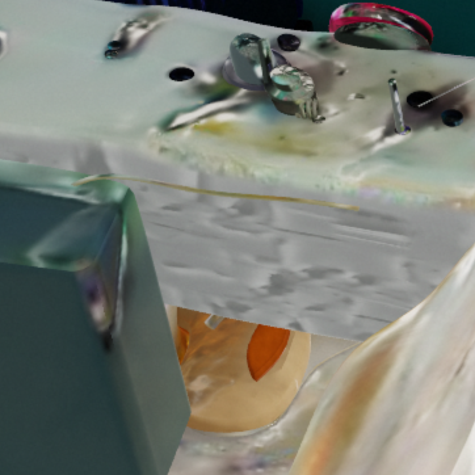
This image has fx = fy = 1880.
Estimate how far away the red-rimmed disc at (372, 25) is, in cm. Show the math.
Actual span ~ 4.3 cm
Edge pixels: (329, 21), (432, 32)
Span in pixels = sqrt((432 - 329)**2 + (32 - 21)**2) = 104 px
Depth = focal length * actual span / span in pixels = 1880 * 4.3 / 104 = 77.7 cm
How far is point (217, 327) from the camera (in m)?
0.957
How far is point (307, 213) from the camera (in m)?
0.725
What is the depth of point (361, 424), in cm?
65.2
